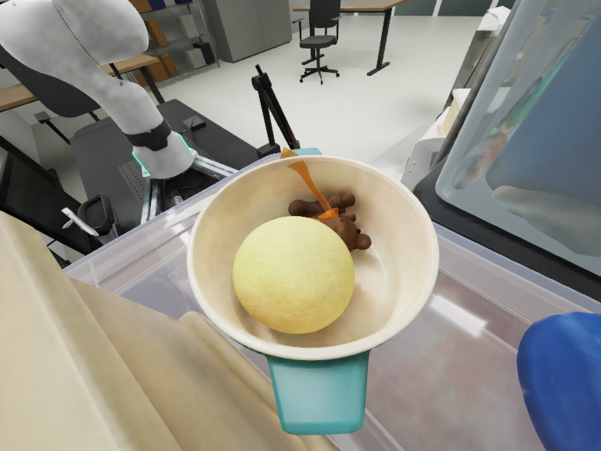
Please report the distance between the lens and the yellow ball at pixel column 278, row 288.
I'd estimate 85 mm.
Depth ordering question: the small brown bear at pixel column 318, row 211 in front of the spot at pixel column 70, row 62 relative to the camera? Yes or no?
yes
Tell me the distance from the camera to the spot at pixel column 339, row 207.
Approximately 151 mm.
